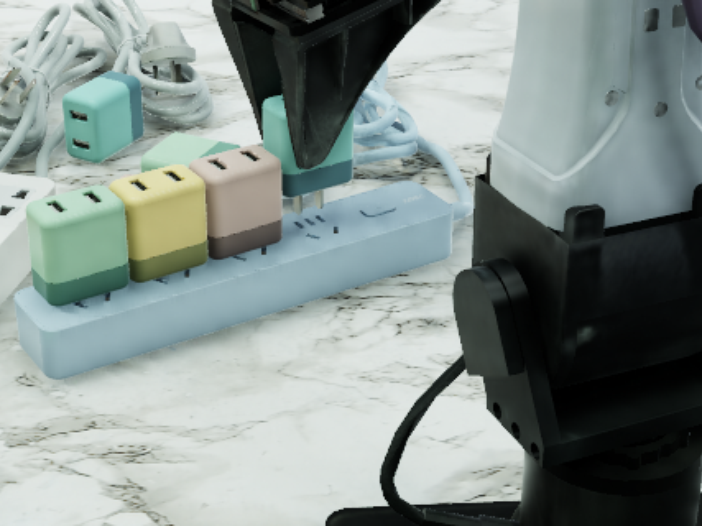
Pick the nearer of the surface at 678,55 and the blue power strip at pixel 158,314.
The surface at 678,55 is nearer the lens.
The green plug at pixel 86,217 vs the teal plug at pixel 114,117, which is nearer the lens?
The green plug is closer.
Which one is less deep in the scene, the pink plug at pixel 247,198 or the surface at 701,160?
Looks like the surface at 701,160.
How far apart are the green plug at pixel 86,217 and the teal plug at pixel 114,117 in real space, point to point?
The distance is about 220 millimetres.
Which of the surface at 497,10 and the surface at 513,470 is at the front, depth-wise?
The surface at 513,470 sits closer.
